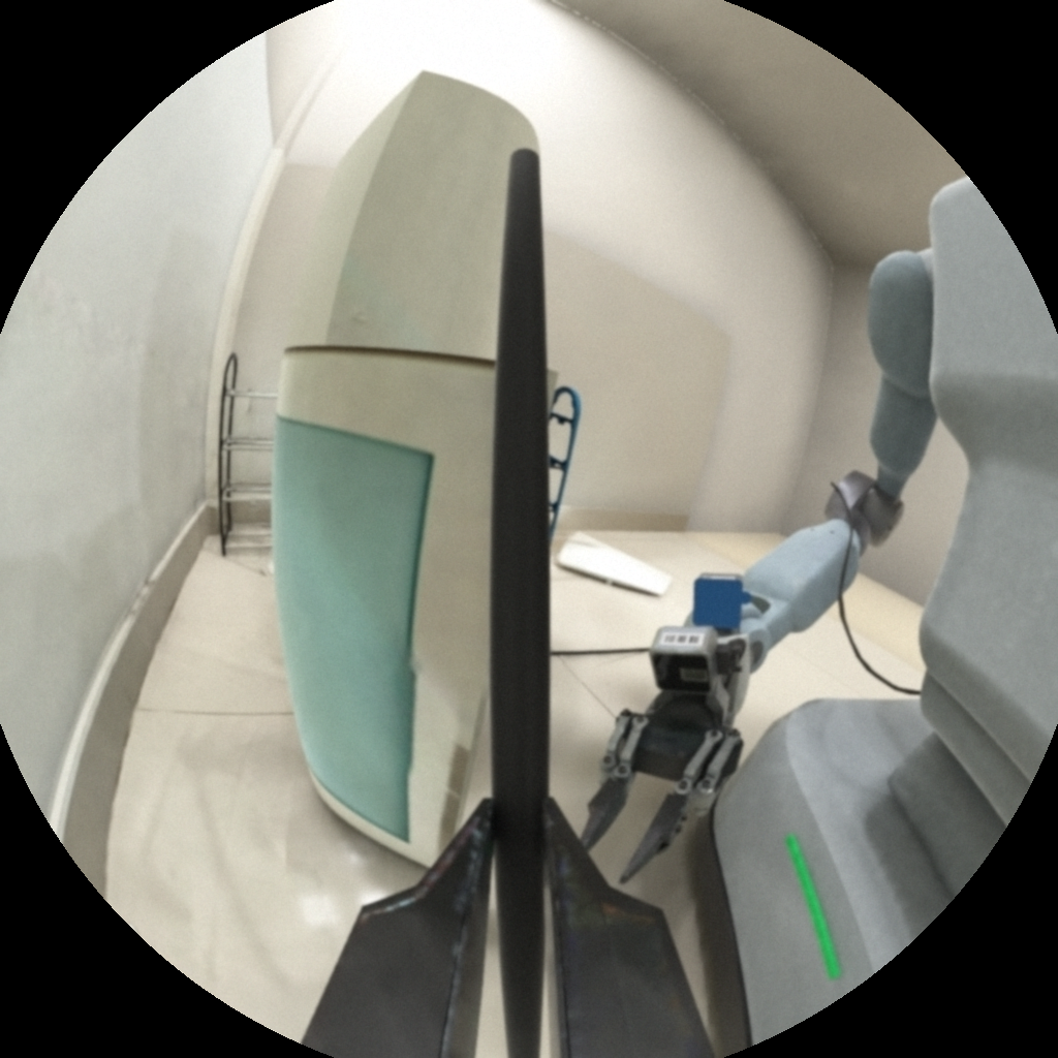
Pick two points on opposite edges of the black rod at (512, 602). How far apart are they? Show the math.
Actual size ≈ 1.0 cm
Edge pixels: (488, 602), (550, 602)
Size in the image = 550 − 488 = 62 px
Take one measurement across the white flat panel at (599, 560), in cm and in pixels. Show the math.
Actual size ≈ 41.2 cm
Edge pixels: (562, 548), (669, 584)
Size in the image = √((669 − 562)² + (584 − 548)²) = 113 px
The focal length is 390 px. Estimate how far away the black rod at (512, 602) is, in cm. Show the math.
Depth = focal length × actual size / size in the image = 390 × 1.0 / 62 = 6.3 cm
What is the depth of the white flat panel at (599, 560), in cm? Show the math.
Depth = focal length × actual size / size in the image = 390 × 41.2 / 113 = 142.2 cm
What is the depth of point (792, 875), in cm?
18.6
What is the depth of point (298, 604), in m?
0.254
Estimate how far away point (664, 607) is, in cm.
116.1
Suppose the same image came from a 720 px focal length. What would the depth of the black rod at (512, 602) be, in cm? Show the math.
Depth = focal length × actual size / size in the image = 720 × 1.0 / 62 = 11.6 cm
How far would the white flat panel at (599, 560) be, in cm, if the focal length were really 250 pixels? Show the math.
Depth = focal length × actual size / size in the image = 250 × 41.2 / 113 = 91.2 cm
